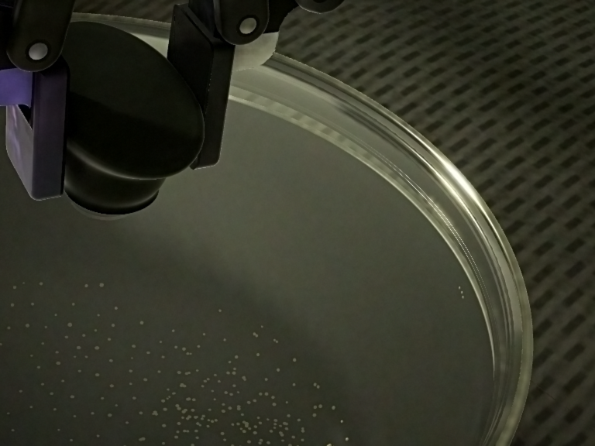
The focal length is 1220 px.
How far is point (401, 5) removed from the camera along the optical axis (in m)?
0.70

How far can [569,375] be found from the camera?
0.54 m

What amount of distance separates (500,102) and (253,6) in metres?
0.39

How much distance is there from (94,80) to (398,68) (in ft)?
1.27

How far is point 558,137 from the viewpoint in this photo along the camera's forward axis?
0.63 m

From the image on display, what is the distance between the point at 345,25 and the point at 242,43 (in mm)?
411

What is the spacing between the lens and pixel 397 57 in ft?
2.19

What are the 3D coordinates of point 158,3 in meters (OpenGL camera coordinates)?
(-0.079, 0.125, -0.696)

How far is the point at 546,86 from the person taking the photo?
664 millimetres

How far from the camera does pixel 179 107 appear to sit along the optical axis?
0.945 ft

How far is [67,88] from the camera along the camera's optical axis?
0.27 meters

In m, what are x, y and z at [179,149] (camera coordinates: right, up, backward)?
(-0.027, 0.017, -0.275)

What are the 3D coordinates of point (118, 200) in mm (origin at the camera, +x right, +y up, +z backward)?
(-43, 5, -293)

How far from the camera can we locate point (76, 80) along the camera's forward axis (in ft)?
0.95

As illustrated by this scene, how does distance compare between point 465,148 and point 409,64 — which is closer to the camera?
point 465,148

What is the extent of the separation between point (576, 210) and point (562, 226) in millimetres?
14

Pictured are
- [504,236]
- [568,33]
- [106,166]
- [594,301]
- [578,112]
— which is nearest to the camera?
[106,166]

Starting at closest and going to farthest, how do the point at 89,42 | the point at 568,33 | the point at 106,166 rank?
the point at 106,166, the point at 89,42, the point at 568,33

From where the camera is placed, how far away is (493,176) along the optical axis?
60.8cm

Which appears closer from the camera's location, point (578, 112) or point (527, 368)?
point (527, 368)

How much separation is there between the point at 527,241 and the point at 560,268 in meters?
0.02

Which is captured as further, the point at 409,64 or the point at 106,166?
the point at 409,64

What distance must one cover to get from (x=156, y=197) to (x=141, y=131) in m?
0.03
